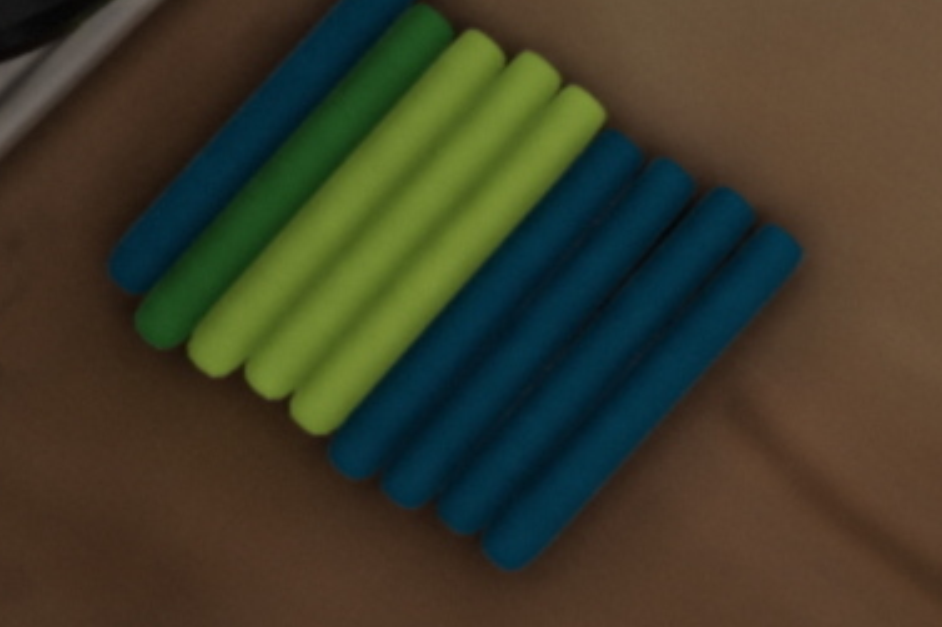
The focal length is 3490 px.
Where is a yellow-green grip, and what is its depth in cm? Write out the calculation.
Pixel: (303, 328)
Edges: (255, 389), (546, 60)
Size in pixels = sqrt((546 - 255)^2 + (389 - 60)^2) = 439 px
Real size ≈ 10.3 cm
Depth = focal length * real size / size in pixels = 3490 * 10.3 / 439 = 81.9 cm
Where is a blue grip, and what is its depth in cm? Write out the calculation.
Pixel: (605, 166)
Edges: (340, 469), (629, 139)
Size in pixels = sqrt((629 - 340)^2 + (469 - 139)^2) = 439 px
Real size ≈ 10.2 cm
Depth = focal length * real size / size in pixels = 3490 * 10.2 / 439 = 81.1 cm
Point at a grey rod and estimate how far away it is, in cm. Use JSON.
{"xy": [66, 73], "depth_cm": 81.6}
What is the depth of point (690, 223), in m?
0.810
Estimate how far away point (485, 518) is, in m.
0.792
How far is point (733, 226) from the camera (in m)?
0.810
